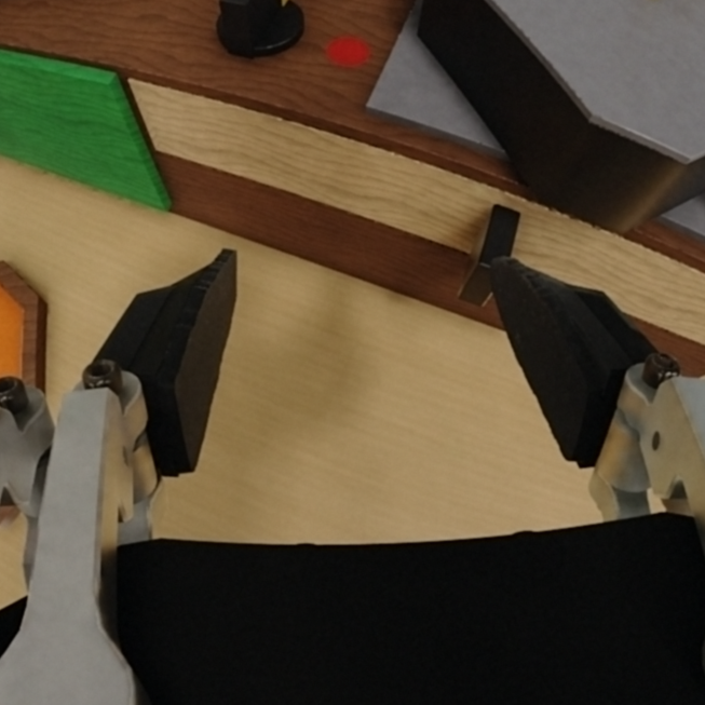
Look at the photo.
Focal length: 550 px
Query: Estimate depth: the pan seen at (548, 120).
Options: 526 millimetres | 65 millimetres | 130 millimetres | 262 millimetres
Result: 130 millimetres
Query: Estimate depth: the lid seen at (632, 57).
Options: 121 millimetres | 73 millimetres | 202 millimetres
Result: 121 millimetres
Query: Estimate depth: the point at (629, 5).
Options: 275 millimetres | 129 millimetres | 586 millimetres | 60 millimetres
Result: 129 millimetres
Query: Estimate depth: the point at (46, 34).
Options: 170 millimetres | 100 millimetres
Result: 170 millimetres
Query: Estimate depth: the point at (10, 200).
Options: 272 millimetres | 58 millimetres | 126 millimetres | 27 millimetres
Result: 272 millimetres
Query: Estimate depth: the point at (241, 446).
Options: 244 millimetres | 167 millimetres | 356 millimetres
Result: 244 millimetres
